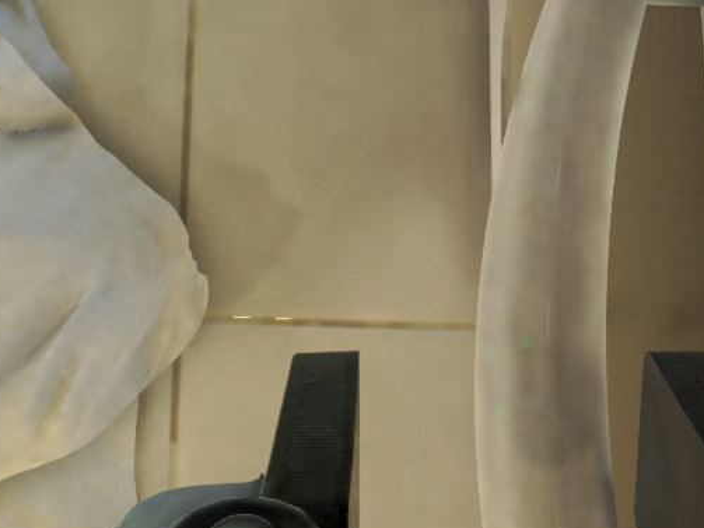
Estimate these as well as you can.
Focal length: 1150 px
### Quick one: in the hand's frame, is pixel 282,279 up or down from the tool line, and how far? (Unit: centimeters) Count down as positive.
4.8

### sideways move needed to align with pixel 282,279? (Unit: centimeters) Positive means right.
-4.3

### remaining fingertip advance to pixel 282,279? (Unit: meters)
0.209

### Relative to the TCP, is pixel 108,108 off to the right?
nope

